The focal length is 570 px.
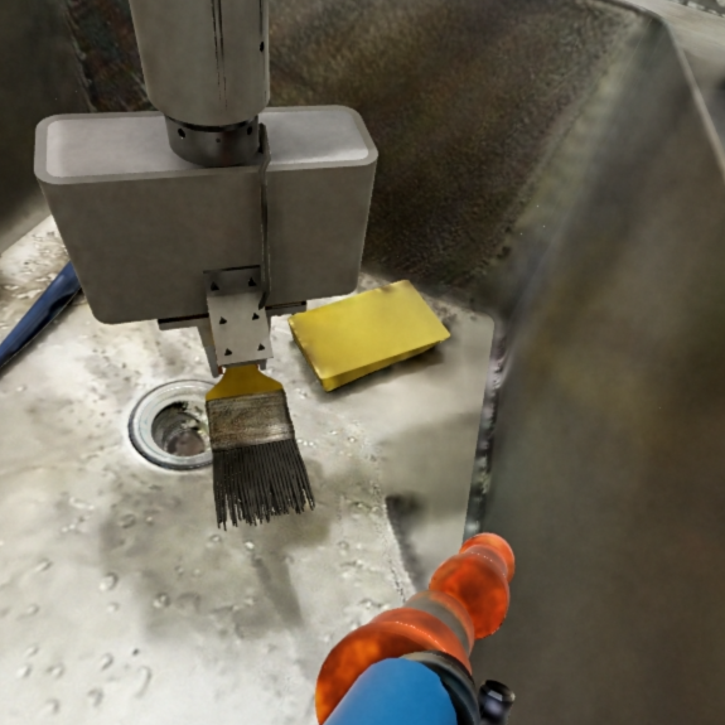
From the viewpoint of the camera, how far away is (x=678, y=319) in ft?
0.750

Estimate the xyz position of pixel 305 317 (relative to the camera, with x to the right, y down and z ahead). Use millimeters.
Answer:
(-51, -41, 514)

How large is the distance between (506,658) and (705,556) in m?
0.159

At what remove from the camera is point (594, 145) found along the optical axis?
45.2 cm

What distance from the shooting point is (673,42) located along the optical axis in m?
0.355

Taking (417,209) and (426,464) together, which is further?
(417,209)

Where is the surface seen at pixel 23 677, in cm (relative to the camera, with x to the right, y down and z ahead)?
(-18.9, 17.6, 31.3)

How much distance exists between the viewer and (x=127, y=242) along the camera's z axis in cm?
24.5

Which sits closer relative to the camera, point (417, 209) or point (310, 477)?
point (310, 477)

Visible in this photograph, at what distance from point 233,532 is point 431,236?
1.105ft

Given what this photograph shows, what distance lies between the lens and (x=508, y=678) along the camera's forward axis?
276 mm

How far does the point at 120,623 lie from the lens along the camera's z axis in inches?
13.51

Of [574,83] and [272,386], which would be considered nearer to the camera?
[272,386]

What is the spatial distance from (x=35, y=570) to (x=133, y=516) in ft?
0.210

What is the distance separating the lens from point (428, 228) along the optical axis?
56.0 cm

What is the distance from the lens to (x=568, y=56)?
0.427 metres

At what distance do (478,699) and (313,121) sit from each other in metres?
0.240
